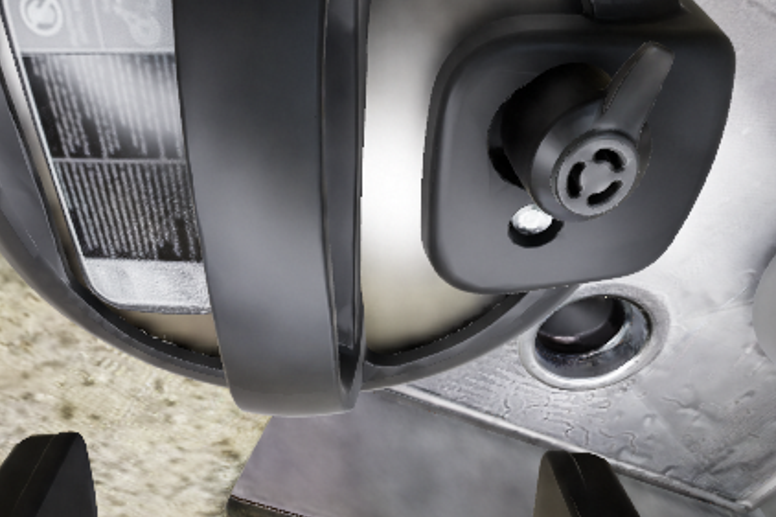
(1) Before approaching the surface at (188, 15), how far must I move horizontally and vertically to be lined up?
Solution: 2.2 centimeters to the left; 6.0 centimeters up
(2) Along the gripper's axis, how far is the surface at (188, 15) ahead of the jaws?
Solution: roughly 4.6 centimeters
